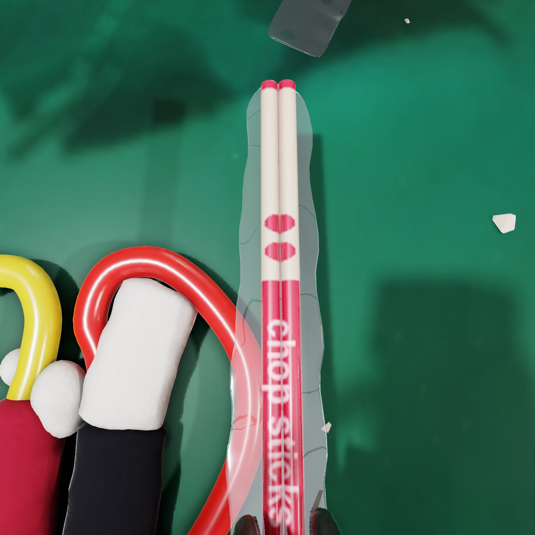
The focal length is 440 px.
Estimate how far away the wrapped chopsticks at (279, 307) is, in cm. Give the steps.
Actual size ≈ 1.9 cm
Opposite edges: (236, 307), (319, 307)
Size in pixels = 319 − 236 = 83 px
Distance from the camera = focal length × actual size / size in pixels = 440 × 1.9 / 83 = 10.1 cm
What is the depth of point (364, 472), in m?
0.136
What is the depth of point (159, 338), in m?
0.123
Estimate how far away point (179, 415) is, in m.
0.138
